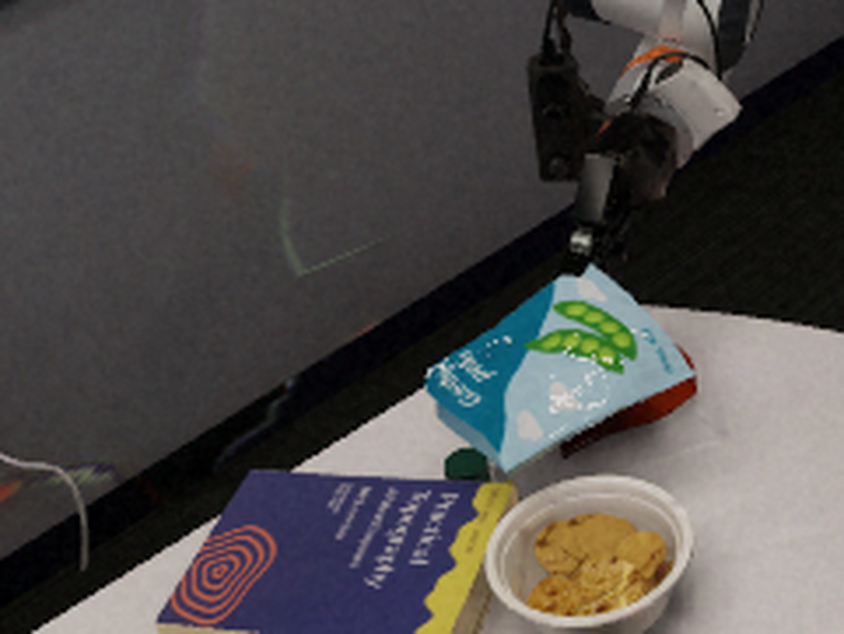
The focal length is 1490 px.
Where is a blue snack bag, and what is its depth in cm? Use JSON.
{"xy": [600, 338], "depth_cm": 116.2}
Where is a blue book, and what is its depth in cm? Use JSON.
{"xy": [253, 586], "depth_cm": 115.9}
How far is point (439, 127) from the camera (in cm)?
266.0
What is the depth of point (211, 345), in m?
2.521
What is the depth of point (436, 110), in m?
2.641
